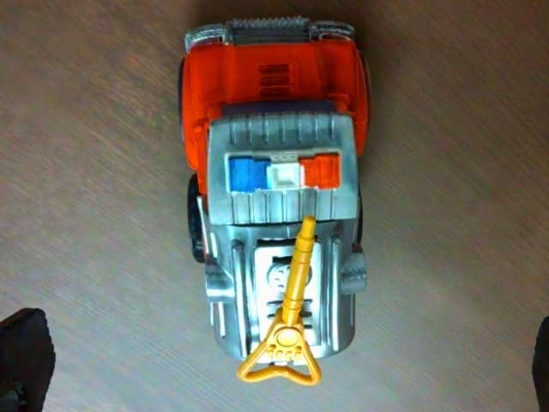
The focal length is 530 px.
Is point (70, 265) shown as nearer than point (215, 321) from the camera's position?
No

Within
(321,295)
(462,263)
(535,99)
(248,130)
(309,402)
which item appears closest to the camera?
(248,130)

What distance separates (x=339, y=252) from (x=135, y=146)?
96 mm

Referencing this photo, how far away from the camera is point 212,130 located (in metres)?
0.13

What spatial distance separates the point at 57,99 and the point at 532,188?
0.19 meters

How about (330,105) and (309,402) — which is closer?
(330,105)

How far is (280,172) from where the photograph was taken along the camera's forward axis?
13.2 centimetres

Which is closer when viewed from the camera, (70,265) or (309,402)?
(70,265)

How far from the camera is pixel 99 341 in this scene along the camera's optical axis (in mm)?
238

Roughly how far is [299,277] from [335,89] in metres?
0.06

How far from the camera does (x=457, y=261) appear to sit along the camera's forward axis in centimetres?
23.2

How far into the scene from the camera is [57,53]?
7.32 inches

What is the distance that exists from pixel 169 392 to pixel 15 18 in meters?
0.17

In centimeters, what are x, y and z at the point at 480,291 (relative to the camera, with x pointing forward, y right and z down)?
(24.0, 9.3, 3.8)

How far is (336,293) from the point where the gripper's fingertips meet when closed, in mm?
53

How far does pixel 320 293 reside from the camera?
0.501ft

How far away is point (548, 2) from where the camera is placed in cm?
18.9

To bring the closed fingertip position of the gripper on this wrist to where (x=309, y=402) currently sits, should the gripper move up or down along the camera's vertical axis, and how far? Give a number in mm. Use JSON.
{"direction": "down", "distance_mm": 71}

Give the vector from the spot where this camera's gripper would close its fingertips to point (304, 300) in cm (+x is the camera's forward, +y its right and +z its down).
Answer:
(5.3, 0.6, 0.2)

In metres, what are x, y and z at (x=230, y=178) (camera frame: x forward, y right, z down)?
(0.133, -0.011, -0.007)

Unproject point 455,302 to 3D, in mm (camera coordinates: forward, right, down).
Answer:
(241, 82, 44)

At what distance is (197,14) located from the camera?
183mm

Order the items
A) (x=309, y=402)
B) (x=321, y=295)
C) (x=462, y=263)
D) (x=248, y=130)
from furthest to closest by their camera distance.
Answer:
(x=309, y=402), (x=462, y=263), (x=321, y=295), (x=248, y=130)

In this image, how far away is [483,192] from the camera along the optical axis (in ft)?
0.72

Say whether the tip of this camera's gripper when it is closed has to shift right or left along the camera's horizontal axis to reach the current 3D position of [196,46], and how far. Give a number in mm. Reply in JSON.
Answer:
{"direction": "left", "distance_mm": 26}

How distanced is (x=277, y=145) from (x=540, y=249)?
15.5 centimetres

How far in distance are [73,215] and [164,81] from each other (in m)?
0.07
